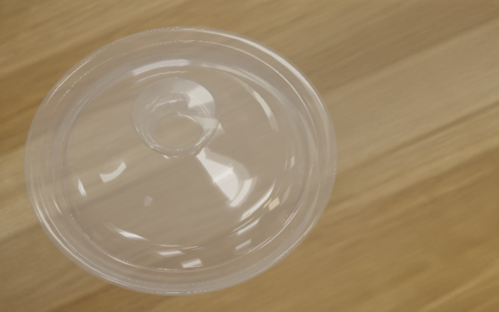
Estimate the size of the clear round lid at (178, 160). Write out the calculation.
True span ≈ 9.3 cm
Edge pixels: (23, 160), (337, 160)
Span in pixels = 337 - 23 = 314 px
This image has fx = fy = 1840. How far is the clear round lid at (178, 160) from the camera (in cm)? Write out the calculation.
Distance = focal length × true span / span in pixels = 1840 × 9.3 / 314 = 54.5 cm
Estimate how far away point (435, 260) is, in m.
0.539
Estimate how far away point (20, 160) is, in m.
0.561
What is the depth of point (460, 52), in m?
0.577
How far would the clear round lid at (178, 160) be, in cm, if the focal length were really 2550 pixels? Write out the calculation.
Distance = focal length × true span / span in pixels = 2550 × 9.3 / 314 = 75.5 cm
